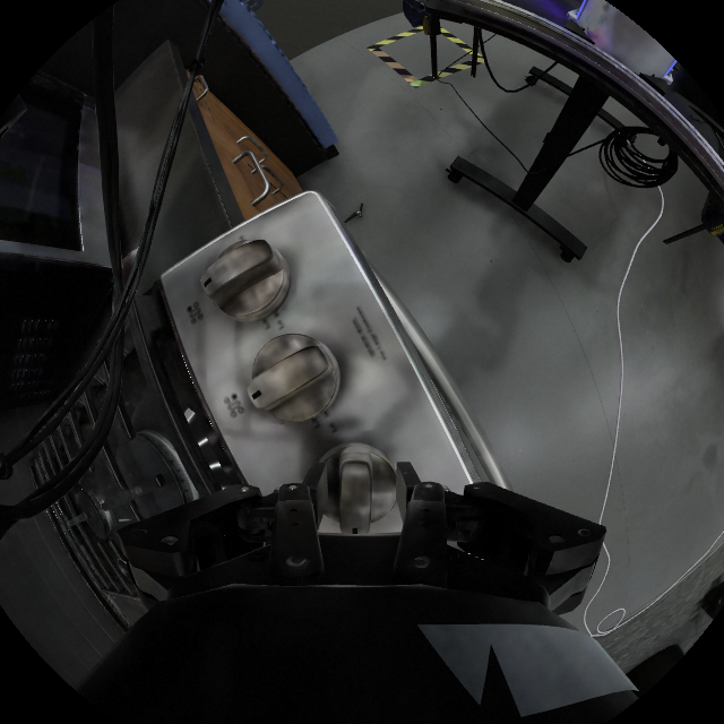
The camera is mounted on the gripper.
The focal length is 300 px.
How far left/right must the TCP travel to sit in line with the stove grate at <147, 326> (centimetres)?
About 14.8 cm to the left.

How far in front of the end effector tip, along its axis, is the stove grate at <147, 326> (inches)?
It's 0.6 in.

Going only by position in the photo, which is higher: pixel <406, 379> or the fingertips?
In the photo, pixel <406, 379> appears higher than the fingertips.

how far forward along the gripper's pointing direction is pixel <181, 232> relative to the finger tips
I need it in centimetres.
11.0 cm along the approach axis.

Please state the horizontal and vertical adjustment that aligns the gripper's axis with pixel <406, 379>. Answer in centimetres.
The gripper should go 2.8 cm to the right and 5.4 cm up.

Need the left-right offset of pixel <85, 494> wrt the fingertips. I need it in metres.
0.391 m to the left, approximately.

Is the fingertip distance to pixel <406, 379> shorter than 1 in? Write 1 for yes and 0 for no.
0

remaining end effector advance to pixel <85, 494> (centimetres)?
Close to 11.8 cm.

